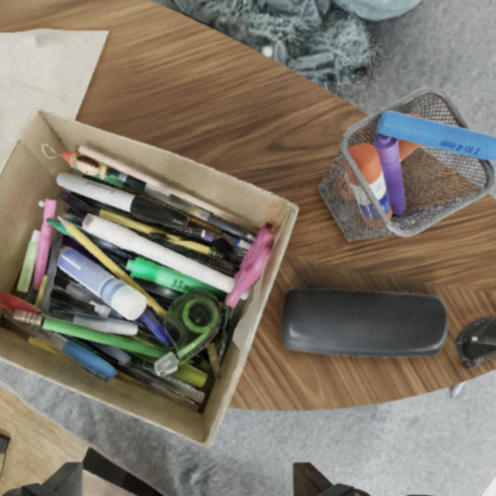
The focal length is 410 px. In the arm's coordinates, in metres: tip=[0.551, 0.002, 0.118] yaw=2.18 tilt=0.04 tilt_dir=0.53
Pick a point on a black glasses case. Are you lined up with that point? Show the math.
Black glasses case: pixel (352, 325)
Going straight down, the gripper lands at: (189, 403)
Offset right in the image ≈ 0.153 m
Offset up in the image ≈ 0.067 m
Image right, in the arm's axes = (cos(yaw), sin(yaw)) = (cos(2.18), sin(2.18)) = (-0.572, 0.820)
Image up, in the arm's axes = (-sin(yaw), cos(yaw)) = (-0.820, -0.572)
Move = offset right × image right + offset up × image up = 0.153 × (-0.572, 0.820) + 0.067 × (-0.820, -0.572) = (-0.142, 0.087) m
New position = tip + move = (0.551, 0.002) + (-0.142, 0.087) = (0.409, 0.089) m
Length of the move = √((-0.142)² + 0.087²) = 0.167 m
Lined up (within 0.02 m)? 0.167 ≥ 0.02, so no
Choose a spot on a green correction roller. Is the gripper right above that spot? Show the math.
Green correction roller: pixel (198, 323)
Going straight down, the gripper lands at: (189, 403)
Offset right in the image ≈ 0.008 m
Offset up in the image ≈ 0.069 m
Image right, in the arm's axes = (cos(yaw), sin(yaw)) = (cos(2.18), sin(2.18)) = (-0.572, 0.820)
Image up, in the arm's axes = (-sin(yaw), cos(yaw)) = (-0.820, -0.572)
Move = offset right × image right + offset up × image up = 0.008 × (-0.572, 0.820) + 0.069 × (-0.820, -0.572) = (-0.061, -0.033) m
New position = tip + move = (0.551, 0.002) + (-0.061, -0.033) = (0.490, -0.031) m
Length of the move = √((-0.061)² + (-0.033)²) = 0.069 m
Lined up (within 0.02 m)? 0.069 ≥ 0.02, so no
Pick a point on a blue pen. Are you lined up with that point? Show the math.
Blue pen: pixel (472, 142)
Going straight down, the gripper lands at: (189, 403)
Offset right in the image ≈ 0.212 m
Offset up in the image ≈ 0.202 m
Image right, in the arm's axes = (cos(yaw), sin(yaw)) = (cos(2.18), sin(2.18)) = (-0.572, 0.820)
Image up, in the arm's axes = (-sin(yaw), cos(yaw)) = (-0.820, -0.572)
Move = offset right × image right + offset up × image up = 0.212 × (-0.572, 0.820) + 0.202 × (-0.820, -0.572) = (-0.287, 0.058) m
New position = tip + move = (0.551, 0.002) + (-0.287, 0.058) = (0.264, 0.060) m
Length of the move = √((-0.287)² + 0.058²) = 0.293 m
Lined up (within 0.02 m)? 0.293 ≥ 0.02, so no
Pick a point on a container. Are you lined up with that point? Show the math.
Container: pixel (400, 223)
Going straight down, the gripper lands at: (189, 403)
Offset right in the image ≈ 0.194 m
Offset up in the image ≈ 0.160 m
Image right, in the arm's axes = (cos(yaw), sin(yaw)) = (cos(2.18), sin(2.18)) = (-0.572, 0.820)
Image up, in the arm's axes = (-sin(yaw), cos(yaw)) = (-0.820, -0.572)
Move = offset right × image right + offset up × image up = 0.194 × (-0.572, 0.820) + 0.160 × (-0.820, -0.572) = (-0.242, 0.068) m
New position = tip + move = (0.551, 0.002) + (-0.242, 0.068) = (0.309, 0.070) m
Length of the move = √((-0.242)² + 0.068²) = 0.251 m
Lined up (within 0.02 m)? 0.251 ≥ 0.02, so no
